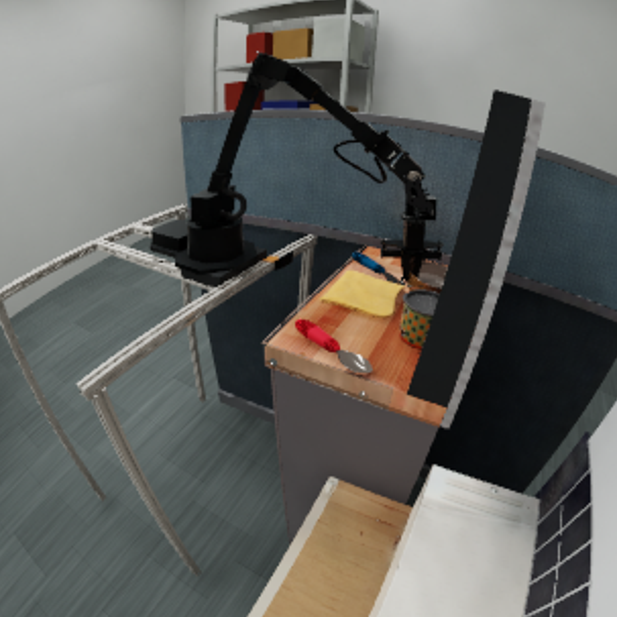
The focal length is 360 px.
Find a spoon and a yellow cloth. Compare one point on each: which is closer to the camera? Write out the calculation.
Spoon: pixel (359, 363), depth ≈ 46.8 cm
Yellow cloth: pixel (381, 294), depth ≈ 59.4 cm
Comparison: 46.8 < 59.4
Closer: spoon
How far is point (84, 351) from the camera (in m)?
1.597
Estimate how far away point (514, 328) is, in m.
0.767
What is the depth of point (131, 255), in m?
0.655
